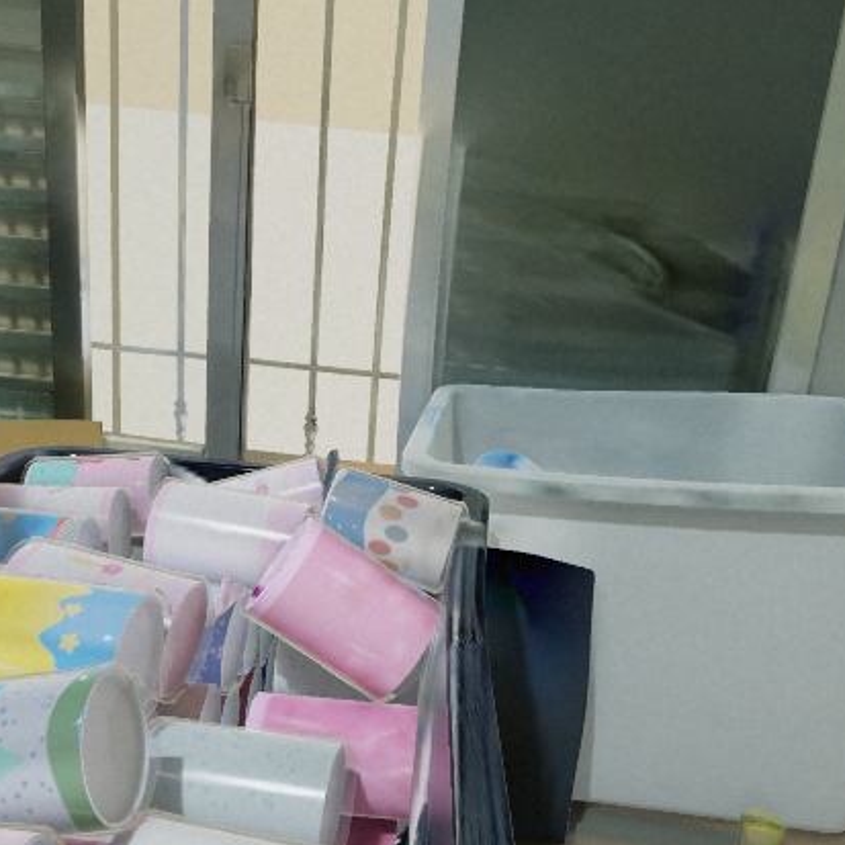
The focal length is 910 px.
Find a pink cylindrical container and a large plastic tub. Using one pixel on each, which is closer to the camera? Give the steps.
Pink cylindrical container: at (328, 580), depth ~ 53.5 cm
Large plastic tub: at (778, 537), depth ~ 85.5 cm
Depths: 53.5 < 85.5
Answer: pink cylindrical container
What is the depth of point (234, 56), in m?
1.146
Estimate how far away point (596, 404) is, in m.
1.220
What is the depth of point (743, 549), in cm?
86.3
